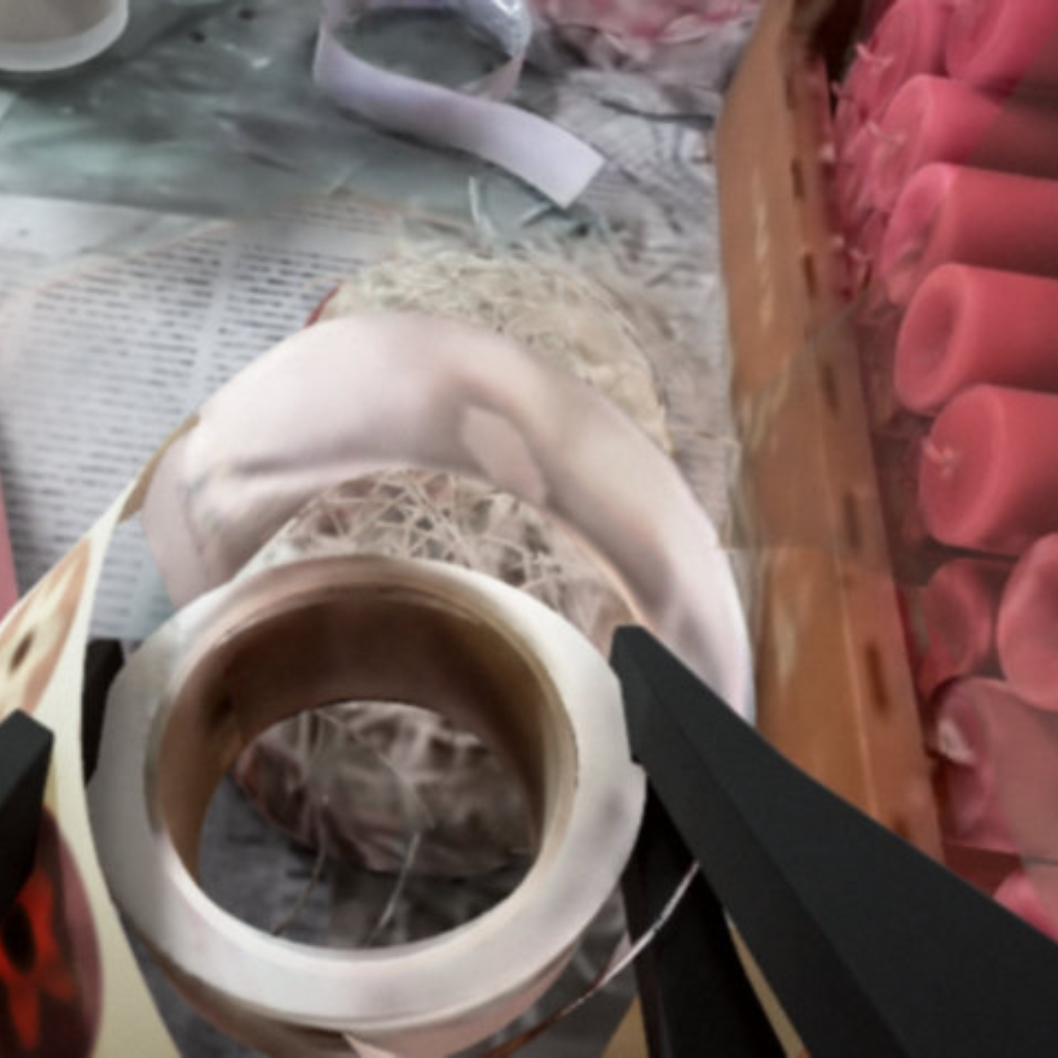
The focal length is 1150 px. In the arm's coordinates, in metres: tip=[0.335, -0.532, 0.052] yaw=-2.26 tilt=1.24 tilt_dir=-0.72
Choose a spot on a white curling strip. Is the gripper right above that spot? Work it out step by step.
White curling strip: pixel (538, 155)
Spot straight below the gripper: (314, 978)
Gap right in the picture ~ 0.069 m
Gap up in the picture ~ 0.270 m
Picture right, in the arm's axes = (cos(yaw), sin(yaw)) = (cos(-2.26), sin(-2.26)) = (-0.636, -0.772)
Picture up, in the arm's axes = (-sin(yaw), cos(yaw)) = (0.772, -0.636)
Move = gap right * picture right + gap up * picture up = 0.069 * (-0.636, -0.772) + 0.270 * (0.772, -0.636) = (0.165, -0.225) m
Target = tip + move = (0.335, -0.532) + (0.165, -0.225) = (0.500, -0.757) m
Length of the move = sqrt(0.165**2 + (-0.225)**2) = 0.279 m
Lined up (within 0.02 m)? 0.279 >= 0.02, so no
